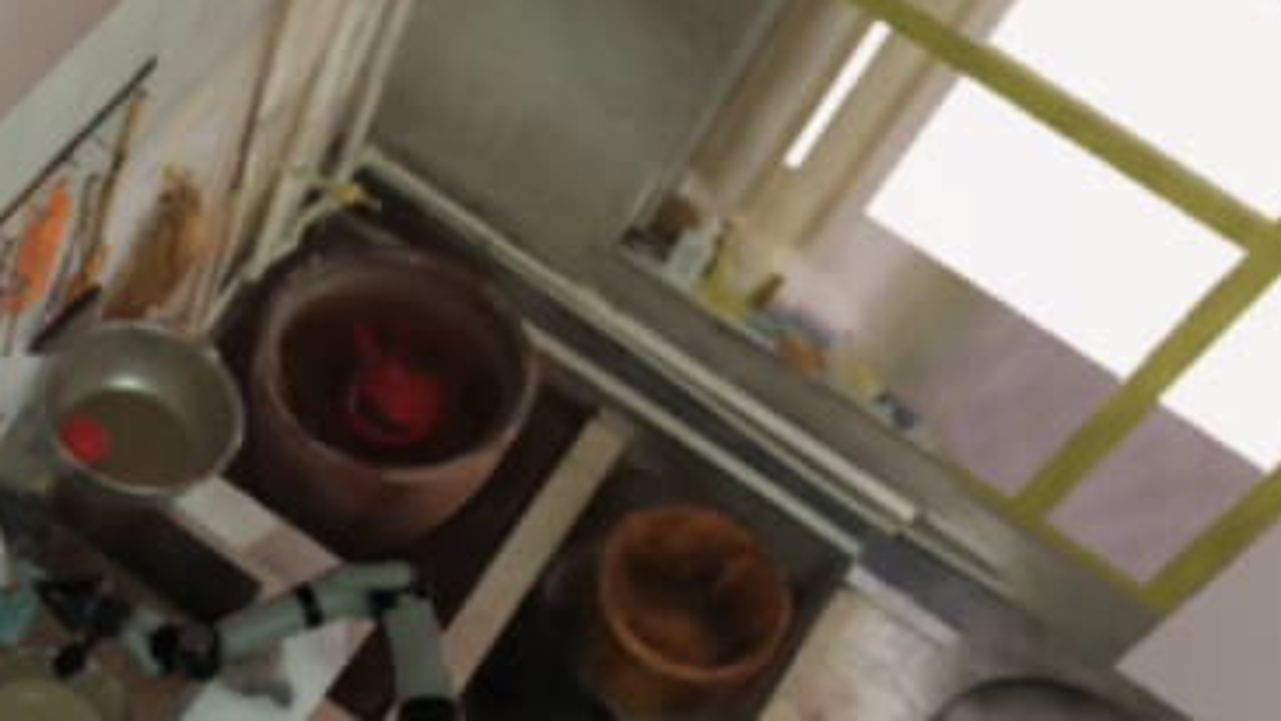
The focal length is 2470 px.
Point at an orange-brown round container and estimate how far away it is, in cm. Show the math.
Pixel: (691, 572)
Edge pixels: (578, 678), (759, 542)
Apparent size = sqrt((759 - 578)^2 + (678 - 542)^2) = 226 px
Physical size ≈ 41.3 cm
Distance = focal length * physical size / apparent size = 2470 * 41.3 / 226 = 451.4 cm
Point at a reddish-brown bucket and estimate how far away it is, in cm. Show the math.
Pixel: (470, 348)
Edge pixels: (395, 245), (395, 545)
Apparent size = 545 - 245 = 300 px
Physical size ≈ 53.7 cm
Distance = focal length * physical size / apparent size = 2470 * 53.7 / 300 = 442.1 cm
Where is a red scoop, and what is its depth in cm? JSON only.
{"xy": [400, 379], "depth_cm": 444.9}
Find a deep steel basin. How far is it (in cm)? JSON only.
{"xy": [113, 369], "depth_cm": 364.5}
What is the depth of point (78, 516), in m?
3.689
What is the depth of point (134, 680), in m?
3.630
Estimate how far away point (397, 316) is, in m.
4.531
